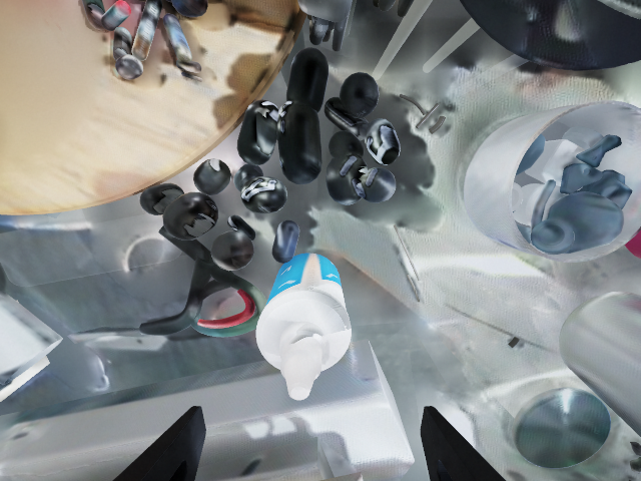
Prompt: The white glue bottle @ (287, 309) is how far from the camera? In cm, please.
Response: 13.5 cm, roughly.

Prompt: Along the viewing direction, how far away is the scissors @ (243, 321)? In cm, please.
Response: 20.2 cm, roughly.

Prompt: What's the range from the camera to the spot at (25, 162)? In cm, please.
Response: 17.2 cm from the camera.

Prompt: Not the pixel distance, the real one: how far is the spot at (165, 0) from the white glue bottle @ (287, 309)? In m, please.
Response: That's roughly 0.172 m.

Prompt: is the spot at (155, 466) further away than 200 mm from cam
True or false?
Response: false

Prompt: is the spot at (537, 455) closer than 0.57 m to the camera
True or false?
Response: true

